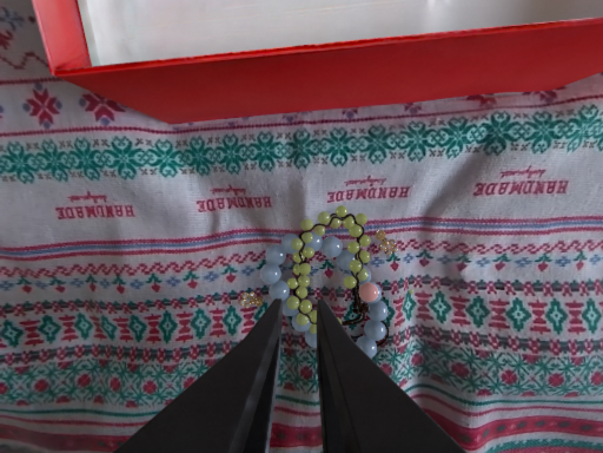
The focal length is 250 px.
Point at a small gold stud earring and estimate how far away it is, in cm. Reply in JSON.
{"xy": [380, 236], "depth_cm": 12.8}
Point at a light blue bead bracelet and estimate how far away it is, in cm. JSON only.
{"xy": [272, 278], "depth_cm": 13.1}
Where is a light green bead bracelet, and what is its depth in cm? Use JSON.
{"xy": [333, 221], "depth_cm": 12.8}
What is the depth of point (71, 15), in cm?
7.2
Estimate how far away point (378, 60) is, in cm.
7.2
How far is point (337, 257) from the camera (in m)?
0.132
